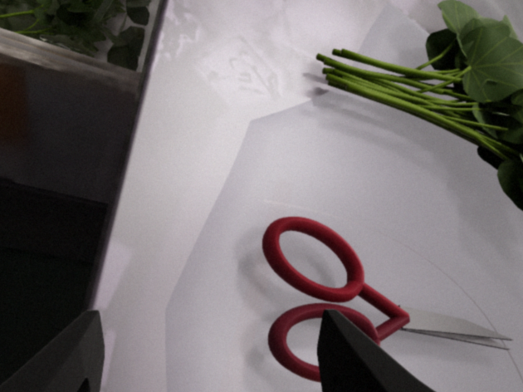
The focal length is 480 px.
**Question:** Which way is pixel column 487, row 341 from the hand, and how far along each of the hand's axes?
**Answer:** Right 18.7 cm, then down 16.2 cm, then forward 14.5 cm

**Question:** In which direction and by how much should the end effector translate sideways to align with the red scissors at pixel column 399, row 316?
**Answer:** Right 11.6 cm

**Question:** By how much, and which way, is pixel column 353, row 32 off to the side of the gripper?
**Answer:** Right 12.7 cm

**Question:** What's the camera's distance to the red scissors at pixel column 399, row 316?
**Answer:** 29.7 cm

